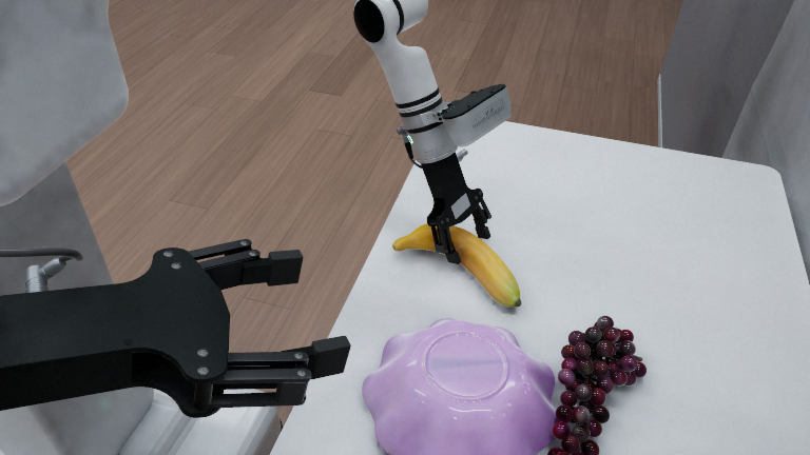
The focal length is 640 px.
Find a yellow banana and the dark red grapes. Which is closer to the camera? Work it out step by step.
Yellow banana: pixel (481, 270), depth: about 84.9 cm
Dark red grapes: pixel (579, 348), depth: about 70.1 cm
Comparison: 70.1 < 84.9
Closer to the camera: dark red grapes
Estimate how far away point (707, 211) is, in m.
1.000
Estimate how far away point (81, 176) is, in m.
2.254
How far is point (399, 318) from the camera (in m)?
0.817
